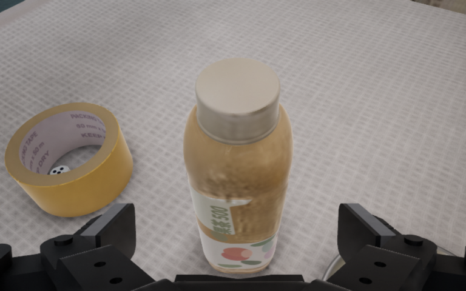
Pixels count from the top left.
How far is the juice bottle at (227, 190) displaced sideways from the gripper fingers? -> Approximately 0.004m to the left.
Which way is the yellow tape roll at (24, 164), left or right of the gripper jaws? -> My answer: left.
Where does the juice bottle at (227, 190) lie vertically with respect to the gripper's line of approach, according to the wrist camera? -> That's 0.007m up, gripper frame.
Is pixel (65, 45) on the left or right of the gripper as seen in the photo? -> From what I can see, left.
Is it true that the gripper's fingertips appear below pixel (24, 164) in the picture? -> Yes.
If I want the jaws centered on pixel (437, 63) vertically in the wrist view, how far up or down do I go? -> Move 0.098m up.
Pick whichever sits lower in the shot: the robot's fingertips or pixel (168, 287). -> In the shot, pixel (168, 287) appears lower than the robot's fingertips.
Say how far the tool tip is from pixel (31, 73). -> That's about 0.419m.
